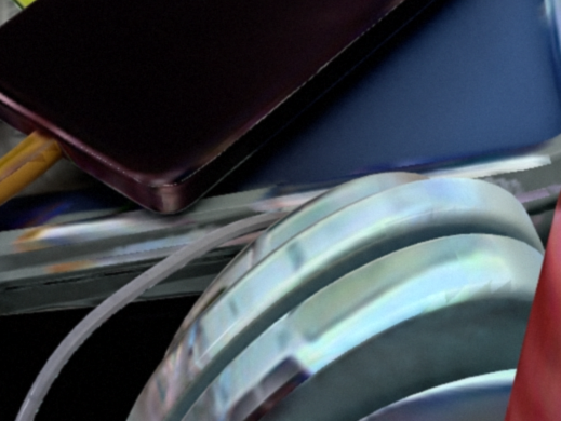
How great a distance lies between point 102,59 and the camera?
580 millimetres

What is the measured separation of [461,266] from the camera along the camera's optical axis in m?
0.49

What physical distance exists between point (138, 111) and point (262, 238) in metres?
0.06

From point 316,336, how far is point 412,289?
0.075 ft

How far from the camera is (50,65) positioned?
57.9cm

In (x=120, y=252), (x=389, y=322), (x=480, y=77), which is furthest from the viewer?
(x=480, y=77)

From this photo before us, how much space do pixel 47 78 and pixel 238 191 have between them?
5.5cm

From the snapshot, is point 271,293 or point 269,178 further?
point 269,178

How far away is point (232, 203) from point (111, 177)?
0.097ft

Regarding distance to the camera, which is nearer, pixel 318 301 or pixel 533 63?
pixel 318 301

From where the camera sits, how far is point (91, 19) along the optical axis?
59.1 cm

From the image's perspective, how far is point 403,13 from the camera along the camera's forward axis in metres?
0.59

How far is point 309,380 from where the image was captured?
1.611 feet

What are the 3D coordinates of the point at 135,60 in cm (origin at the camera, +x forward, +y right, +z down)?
(57.9, -3.6, -3.7)

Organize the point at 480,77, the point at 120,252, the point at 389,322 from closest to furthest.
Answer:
the point at 389,322
the point at 120,252
the point at 480,77

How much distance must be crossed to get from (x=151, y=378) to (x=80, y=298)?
49mm

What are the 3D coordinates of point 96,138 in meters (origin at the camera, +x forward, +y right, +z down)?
(0.559, -0.044, -0.017)

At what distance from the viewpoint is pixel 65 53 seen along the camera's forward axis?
1.911ft

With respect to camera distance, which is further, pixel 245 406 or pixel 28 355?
pixel 28 355

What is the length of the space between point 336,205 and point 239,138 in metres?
0.05

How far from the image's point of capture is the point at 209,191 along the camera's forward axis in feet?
1.88

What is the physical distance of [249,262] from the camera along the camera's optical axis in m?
0.53

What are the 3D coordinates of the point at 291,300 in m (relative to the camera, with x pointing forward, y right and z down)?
(0.504, 0.002, 0.020)
